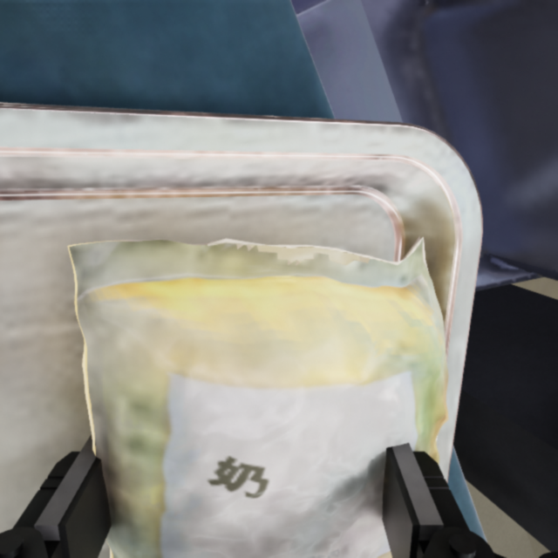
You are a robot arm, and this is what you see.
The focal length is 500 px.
Query: If I'm looking through this camera, how far away is the point at column 294, row 234 (m)?
Result: 0.162
Query: What's the depth to the point at column 454, row 230 (m)?
Result: 0.165
Query: Give the depth of the point at column 404, row 119 relative to the camera. (in m)
Result: 0.351
Query: Is the point at column 466, row 328 nearer to the camera than the point at column 216, row 370, or the other way round?
Result: point at column 216, row 370
Query: Which lies at a shorter distance from the camera: the point at column 125, row 122 or the point at column 532, row 17?
Result: point at column 125, row 122
Query: I'd like to know the distance between the point at column 404, row 119 and the point at column 454, row 230. (in m)
Result: 0.212
